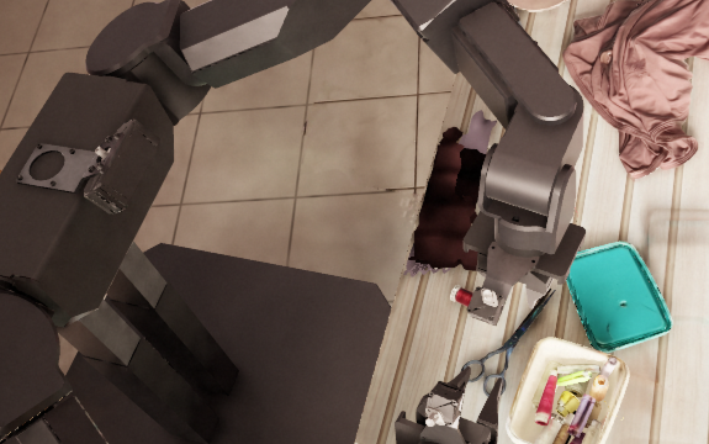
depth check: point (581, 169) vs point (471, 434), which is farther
point (581, 169)
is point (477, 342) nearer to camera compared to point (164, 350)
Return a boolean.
true
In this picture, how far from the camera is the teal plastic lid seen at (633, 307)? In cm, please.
95.5 cm
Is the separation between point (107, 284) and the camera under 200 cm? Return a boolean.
true
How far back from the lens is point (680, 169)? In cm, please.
105.0 cm
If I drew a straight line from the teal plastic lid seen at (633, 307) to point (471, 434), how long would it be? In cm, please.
30.0 cm
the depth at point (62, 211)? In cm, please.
87.5 cm
